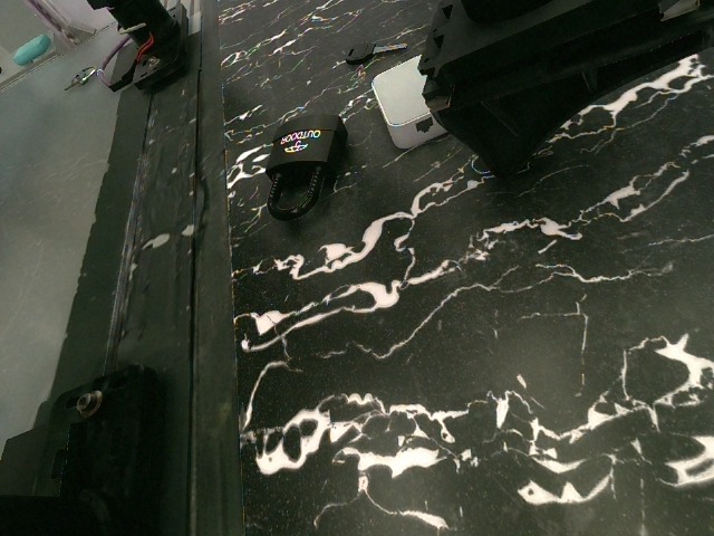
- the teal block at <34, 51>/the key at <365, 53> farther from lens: the teal block
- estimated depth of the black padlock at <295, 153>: 28.0 cm
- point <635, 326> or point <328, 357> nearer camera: point <635, 326>
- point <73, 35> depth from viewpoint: 75.8 cm
